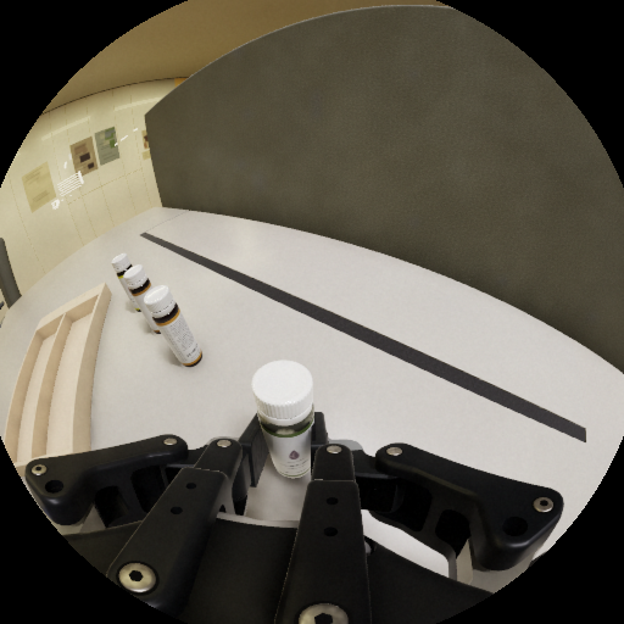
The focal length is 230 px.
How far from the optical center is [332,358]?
198 millimetres

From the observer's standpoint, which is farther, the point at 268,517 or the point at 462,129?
the point at 462,129

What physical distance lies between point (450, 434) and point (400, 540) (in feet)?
0.287

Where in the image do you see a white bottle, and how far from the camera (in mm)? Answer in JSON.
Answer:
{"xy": [283, 450], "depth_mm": 88}

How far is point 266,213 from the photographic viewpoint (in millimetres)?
435

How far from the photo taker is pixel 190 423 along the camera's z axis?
0.150m

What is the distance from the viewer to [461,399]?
0.519ft

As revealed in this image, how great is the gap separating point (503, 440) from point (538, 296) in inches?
8.69

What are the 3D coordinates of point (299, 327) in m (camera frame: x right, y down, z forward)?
(-0.013, 0.015, 0.226)

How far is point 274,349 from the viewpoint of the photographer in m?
0.207

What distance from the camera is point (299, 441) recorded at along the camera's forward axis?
8.6 centimetres

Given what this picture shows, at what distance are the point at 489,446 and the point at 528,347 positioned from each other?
0.149 meters

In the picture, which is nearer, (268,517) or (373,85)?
(268,517)

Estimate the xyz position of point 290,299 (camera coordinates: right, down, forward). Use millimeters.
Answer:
(-24, -14, 260)

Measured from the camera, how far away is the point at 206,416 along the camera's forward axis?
0.513 ft

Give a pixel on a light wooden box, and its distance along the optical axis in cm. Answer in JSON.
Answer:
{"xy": [56, 340], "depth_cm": 17.8}

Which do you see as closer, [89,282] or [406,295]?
[406,295]

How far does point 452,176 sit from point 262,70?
0.350 meters

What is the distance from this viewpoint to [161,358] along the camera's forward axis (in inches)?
7.71
